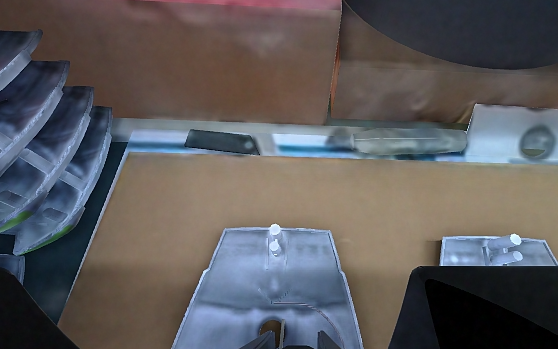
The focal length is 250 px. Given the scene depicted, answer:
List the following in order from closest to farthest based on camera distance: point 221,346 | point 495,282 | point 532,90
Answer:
point 495,282 < point 221,346 < point 532,90

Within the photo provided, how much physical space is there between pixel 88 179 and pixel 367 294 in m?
0.190

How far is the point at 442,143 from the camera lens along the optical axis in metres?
0.168

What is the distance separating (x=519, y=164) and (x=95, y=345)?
0.956 feet

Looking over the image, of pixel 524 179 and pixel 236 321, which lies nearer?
pixel 236 321

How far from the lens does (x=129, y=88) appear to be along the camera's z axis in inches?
7.64

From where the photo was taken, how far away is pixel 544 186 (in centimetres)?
15.7

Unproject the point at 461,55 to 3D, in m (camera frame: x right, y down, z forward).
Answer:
(0.120, -0.077, 0.149)

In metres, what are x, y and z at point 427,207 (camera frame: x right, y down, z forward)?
(0.103, 0.023, 0.159)

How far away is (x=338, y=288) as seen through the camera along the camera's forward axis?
0.439 feet

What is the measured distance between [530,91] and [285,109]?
17.9 cm

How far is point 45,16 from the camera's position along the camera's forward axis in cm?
15.1

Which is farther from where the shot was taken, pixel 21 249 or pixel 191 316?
pixel 21 249

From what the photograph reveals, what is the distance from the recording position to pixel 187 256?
161 mm

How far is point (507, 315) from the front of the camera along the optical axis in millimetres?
17

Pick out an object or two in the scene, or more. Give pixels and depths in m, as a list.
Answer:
- dark round tub [553, 12]: 0.115 m

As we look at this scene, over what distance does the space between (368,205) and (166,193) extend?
0.136m

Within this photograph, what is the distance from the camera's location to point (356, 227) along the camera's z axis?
15.8 cm
